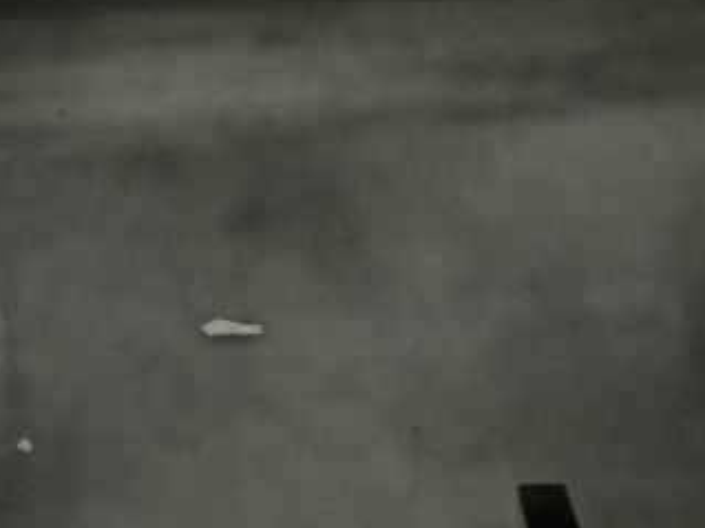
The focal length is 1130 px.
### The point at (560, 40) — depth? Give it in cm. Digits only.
32

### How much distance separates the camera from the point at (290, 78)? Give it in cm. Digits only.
32

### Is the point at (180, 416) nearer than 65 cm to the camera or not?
yes

